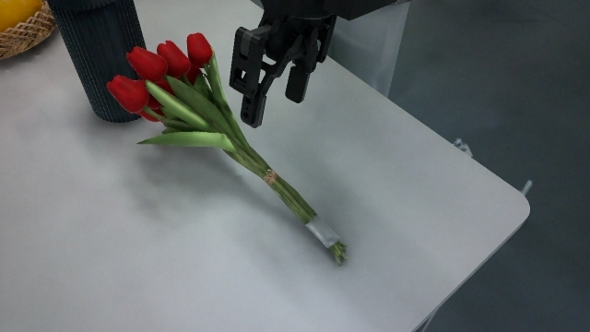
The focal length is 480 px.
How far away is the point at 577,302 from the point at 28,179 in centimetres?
137.0

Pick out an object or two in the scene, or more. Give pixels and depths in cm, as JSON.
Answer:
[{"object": "red flowers", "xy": [198, 110], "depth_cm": 54.5}, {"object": "wicker basket", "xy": [7, 49], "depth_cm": 73.8}]

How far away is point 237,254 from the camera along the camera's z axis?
1.816 ft

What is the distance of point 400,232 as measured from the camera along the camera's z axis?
0.576m

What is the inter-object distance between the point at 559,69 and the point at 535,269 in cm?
97.5

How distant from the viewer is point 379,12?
959 mm

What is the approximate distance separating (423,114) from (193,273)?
1.401 meters

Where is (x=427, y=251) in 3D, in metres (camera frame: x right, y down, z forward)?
(0.155, 0.100, 0.560)

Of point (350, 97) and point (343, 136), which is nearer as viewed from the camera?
point (343, 136)

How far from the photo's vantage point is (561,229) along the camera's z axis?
1.467 metres

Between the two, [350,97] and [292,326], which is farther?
[350,97]

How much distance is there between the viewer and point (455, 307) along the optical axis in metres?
1.302

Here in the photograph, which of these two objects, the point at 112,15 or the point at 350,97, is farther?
the point at 350,97

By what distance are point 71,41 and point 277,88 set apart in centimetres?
29.1

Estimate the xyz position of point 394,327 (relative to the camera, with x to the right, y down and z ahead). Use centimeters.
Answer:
(10.4, 17.0, 50.2)

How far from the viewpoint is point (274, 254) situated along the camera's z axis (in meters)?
0.554

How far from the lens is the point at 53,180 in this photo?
61.6 centimetres

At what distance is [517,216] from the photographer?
1.948 ft
